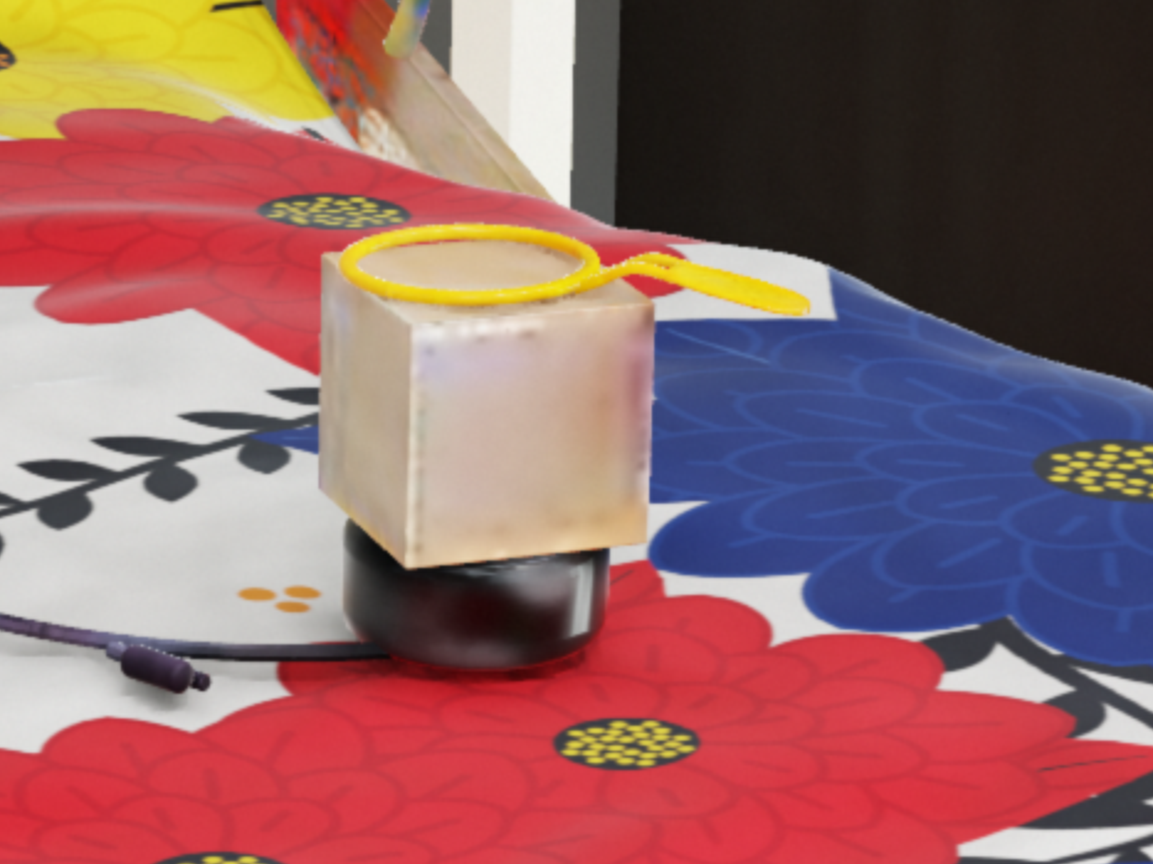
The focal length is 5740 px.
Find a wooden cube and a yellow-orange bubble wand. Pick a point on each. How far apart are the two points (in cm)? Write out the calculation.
Wooden cube: pixel (467, 396), depth ≈ 127.9 cm
Yellow-orange bubble wand: pixel (771, 299), depth ≈ 127.1 cm
Gap in the image plane ≈ 7.0 cm
Depth gap = 127.9 − 127.1 = 0.8 cm
Total distance = √(gap in the image plane² + depth gap²) = √(7.0² + 0.8²) = 7.0 cm
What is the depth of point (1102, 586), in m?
1.37
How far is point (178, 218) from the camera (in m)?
1.65
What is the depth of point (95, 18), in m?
1.84
